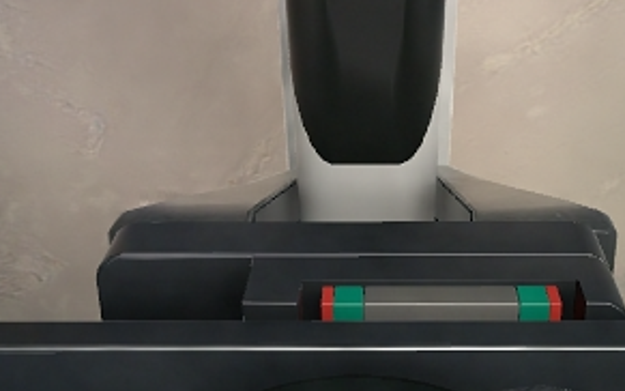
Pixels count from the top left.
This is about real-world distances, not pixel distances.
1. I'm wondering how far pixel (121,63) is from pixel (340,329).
I'd say 245 mm.
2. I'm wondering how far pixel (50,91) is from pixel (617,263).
I'd say 223 mm.
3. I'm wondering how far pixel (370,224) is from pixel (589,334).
I'd say 35 mm.
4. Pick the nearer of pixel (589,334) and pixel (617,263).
Pixel (589,334) is nearer the lens.
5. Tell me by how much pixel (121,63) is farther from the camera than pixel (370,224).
About 207 mm further away.
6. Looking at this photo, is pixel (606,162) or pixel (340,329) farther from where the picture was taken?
That would be pixel (606,162).
